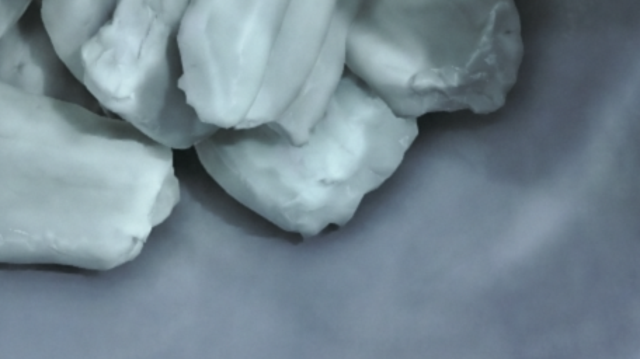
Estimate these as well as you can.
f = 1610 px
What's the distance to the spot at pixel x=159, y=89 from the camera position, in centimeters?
Close to 17.3 cm.
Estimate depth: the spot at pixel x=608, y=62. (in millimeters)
It's roughly 165 mm from the lens.
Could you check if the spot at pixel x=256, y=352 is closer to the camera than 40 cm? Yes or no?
Yes
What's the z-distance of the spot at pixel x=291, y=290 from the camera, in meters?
Estimated at 0.183 m.
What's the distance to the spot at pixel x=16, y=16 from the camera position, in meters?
It's 0.185 m away.
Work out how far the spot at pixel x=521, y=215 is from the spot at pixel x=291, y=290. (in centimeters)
Looks like 2.9 cm.
